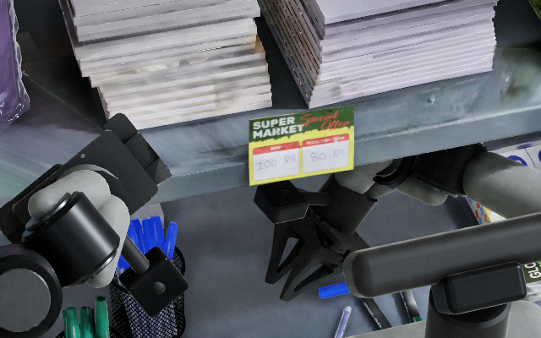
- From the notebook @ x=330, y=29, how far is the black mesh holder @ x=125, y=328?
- Roughly 0.50 m
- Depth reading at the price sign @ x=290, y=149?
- Roughly 1.66 m
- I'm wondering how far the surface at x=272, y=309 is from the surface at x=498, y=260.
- Roughly 0.78 m
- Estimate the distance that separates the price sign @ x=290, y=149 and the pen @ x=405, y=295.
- Roughly 0.44 m
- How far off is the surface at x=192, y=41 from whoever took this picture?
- Roughly 1.67 m
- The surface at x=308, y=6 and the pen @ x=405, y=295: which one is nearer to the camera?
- The surface at x=308, y=6
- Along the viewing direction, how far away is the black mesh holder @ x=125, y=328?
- Roughly 1.98 m
